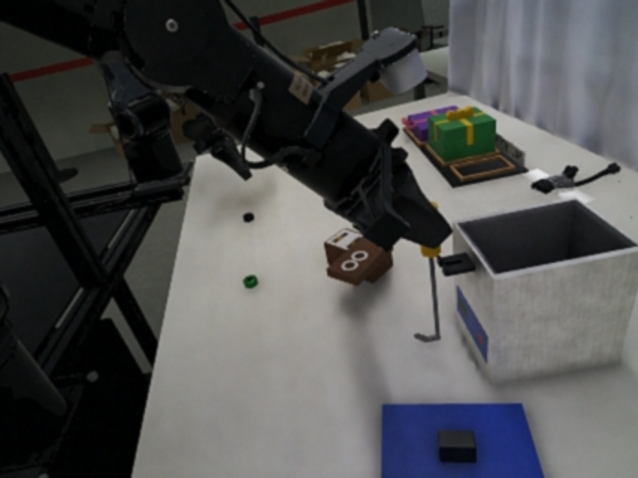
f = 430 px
point-to-point distance the tray at pixel <471, 171>–the yellow knob at pixel <437, 253> = 42 centimeters
closer one (the yellow knob at pixel <437, 253>, point <200, 233>) = the yellow knob at pixel <437, 253>
range to the tray at pixel <471, 171> = 72 centimeters
the wooden box at pixel <363, 254> / the light grey box at pixel <544, 278> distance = 21 centimeters
Euclidean distance point <520, 378> to point <200, 233> = 52 centimeters
the wooden box at pixel <363, 254> depth from viewpoint = 50 centimeters
